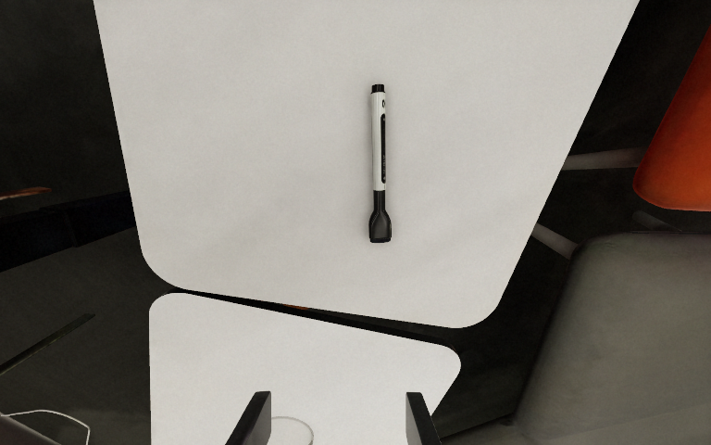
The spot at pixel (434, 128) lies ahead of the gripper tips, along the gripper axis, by 66 mm.
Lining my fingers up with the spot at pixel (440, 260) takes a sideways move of 91 mm to the right.
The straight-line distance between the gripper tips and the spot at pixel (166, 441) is 390 mm.
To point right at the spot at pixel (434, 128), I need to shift 71 mm to the right and 161 mm up.
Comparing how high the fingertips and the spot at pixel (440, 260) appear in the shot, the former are lower.
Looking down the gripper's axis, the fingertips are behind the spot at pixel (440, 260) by 101 mm.
